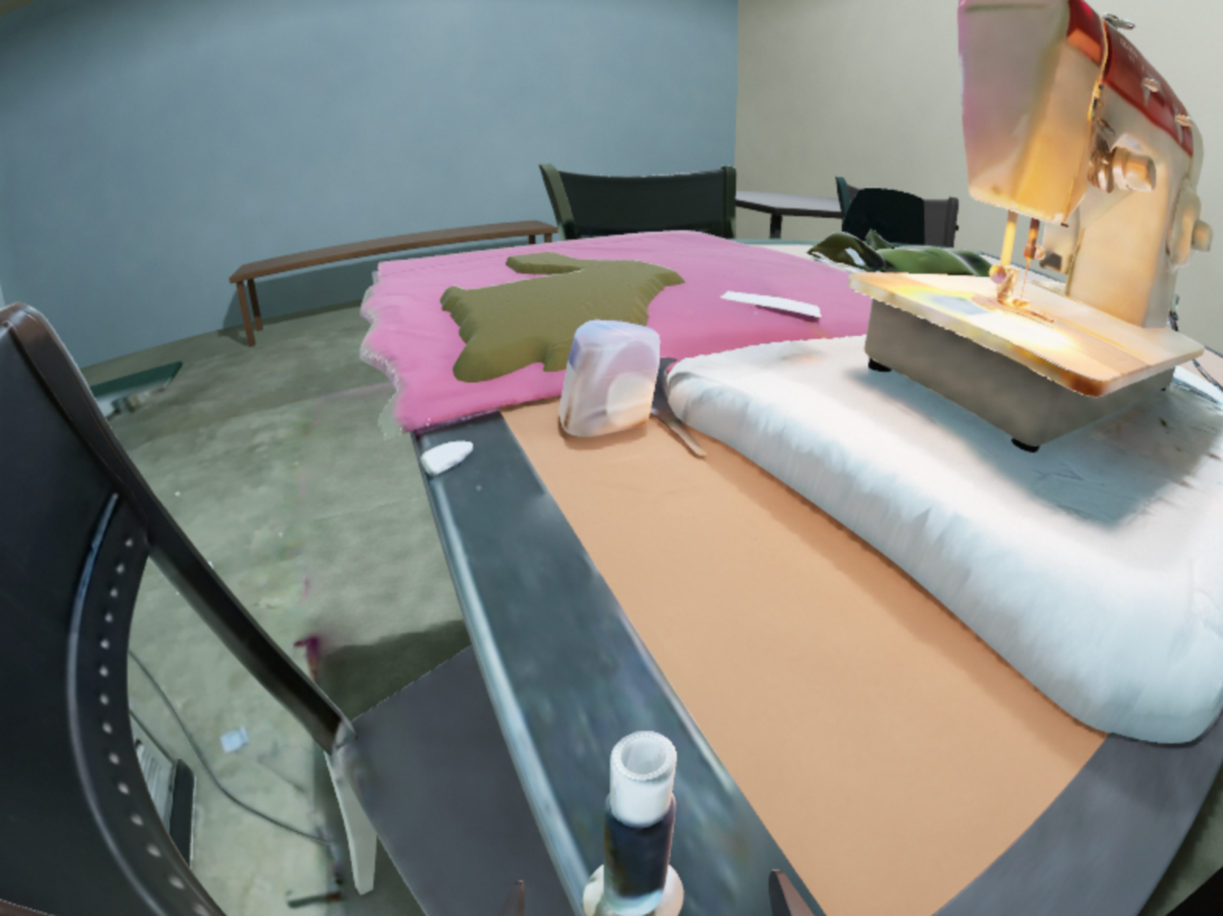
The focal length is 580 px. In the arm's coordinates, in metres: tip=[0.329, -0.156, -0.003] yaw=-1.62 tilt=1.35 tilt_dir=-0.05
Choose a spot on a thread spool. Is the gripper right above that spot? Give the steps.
Thread spool: at (613, 898)
Where the gripper would land: (640, 910)
Error right in the picture ~ -0.006 m
Error up in the picture ~ 0.003 m
Picture right, in the arm's axes = (cos(yaw), sin(yaw)) = (cos(-1.62), sin(-1.62)) = (-0.049, -0.999)
Picture up, in the arm's axes = (-sin(yaw), cos(yaw)) = (0.999, -0.049)
Move = error right * picture right + error up * picture up = -0.006 * (-0.049, -0.999) + 0.003 * (0.999, -0.049) = (0.003, 0.006) m
Goal = tip + move = (0.329, -0.156) + (0.003, 0.006) = (0.332, -0.150) m
Length of the move = sqrt(0.003**2 + 0.006**2) = 0.007 m
Lined up (within 0.02 m)? 0.007 < 0.02, so yes
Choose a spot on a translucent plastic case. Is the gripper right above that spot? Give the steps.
Translucent plastic case: at (616, 397)
Where the gripper would land: (640, 910)
Error right in the picture ~ 0.001 m
Error up in the picture ~ 0.259 m
Picture right, in the arm's axes = (cos(yaw), sin(yaw)) = (cos(-1.62), sin(-1.62)) = (-0.049, -0.999)
Picture up, in the arm's axes = (-sin(yaw), cos(yaw)) = (0.999, -0.049)
Move = error right * picture right + error up * picture up = 0.001 * (-0.049, -0.999) + 0.259 * (0.999, -0.049) = (0.259, -0.014) m
Goal = tip + move = (0.329, -0.156) + (0.259, -0.014) = (0.588, -0.170) m
Length of the move = sqrt(0.259**2 + (-0.014)**2) = 0.259 m
Lined up (within 0.02 m)? 0.259 >= 0.02, so no
